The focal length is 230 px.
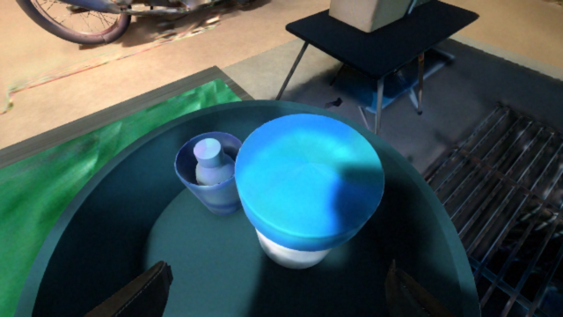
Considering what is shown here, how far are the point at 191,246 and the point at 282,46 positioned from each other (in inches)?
65.26

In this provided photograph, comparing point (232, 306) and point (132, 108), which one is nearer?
point (232, 306)

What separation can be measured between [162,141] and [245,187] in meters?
0.123

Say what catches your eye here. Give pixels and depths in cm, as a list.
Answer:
- metal grate (532, 307): 67.7 cm
- blue lid (300, 202): 11.6 cm
- motorbike (113, 8): 135.9 cm

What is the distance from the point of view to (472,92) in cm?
135.1

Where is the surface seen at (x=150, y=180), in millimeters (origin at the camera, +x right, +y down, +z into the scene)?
(-118, 20, 207)

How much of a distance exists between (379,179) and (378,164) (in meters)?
0.010

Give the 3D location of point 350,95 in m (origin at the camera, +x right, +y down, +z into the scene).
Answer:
(0.408, -0.371, 1.348)

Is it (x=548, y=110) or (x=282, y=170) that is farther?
(x=548, y=110)

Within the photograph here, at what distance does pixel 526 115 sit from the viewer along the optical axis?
1223 mm

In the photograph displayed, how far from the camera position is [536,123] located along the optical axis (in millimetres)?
1167

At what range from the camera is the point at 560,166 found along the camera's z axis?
1014mm

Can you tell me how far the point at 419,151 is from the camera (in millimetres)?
1076

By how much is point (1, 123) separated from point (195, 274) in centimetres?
163.8

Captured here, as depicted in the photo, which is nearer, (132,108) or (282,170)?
(282,170)

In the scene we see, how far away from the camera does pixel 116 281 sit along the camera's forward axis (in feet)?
0.577

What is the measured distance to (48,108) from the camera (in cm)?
120.0

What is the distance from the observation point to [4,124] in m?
1.128
